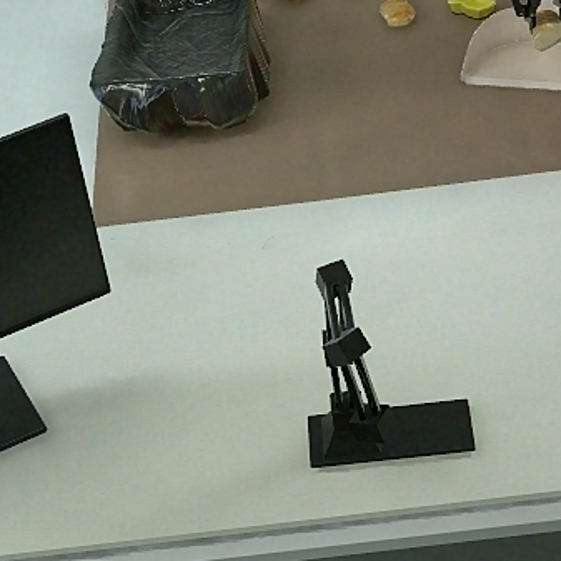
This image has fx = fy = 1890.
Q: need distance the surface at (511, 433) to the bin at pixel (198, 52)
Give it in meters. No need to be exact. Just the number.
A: 1.0
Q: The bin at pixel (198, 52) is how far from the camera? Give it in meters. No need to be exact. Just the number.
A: 3.4
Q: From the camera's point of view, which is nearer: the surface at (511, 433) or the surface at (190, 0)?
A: surface at (511, 433)
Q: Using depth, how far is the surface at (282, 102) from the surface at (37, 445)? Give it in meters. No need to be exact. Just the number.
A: 0.9
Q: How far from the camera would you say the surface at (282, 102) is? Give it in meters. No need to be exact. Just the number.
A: 3.3
